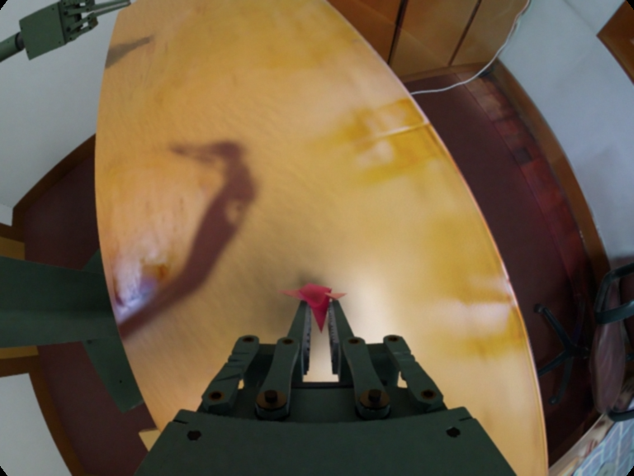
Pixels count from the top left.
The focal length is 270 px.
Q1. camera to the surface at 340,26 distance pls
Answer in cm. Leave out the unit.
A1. 36.9

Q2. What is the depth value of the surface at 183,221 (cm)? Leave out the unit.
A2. 30.6

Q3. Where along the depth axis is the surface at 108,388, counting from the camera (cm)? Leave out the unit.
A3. 66.6

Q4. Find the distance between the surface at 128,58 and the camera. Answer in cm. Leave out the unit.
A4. 38.9

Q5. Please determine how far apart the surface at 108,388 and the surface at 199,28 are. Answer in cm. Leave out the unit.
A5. 114.1

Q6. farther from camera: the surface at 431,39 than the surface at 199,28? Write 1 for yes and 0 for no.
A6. 1

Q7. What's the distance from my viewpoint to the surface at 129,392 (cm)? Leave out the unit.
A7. 66.6

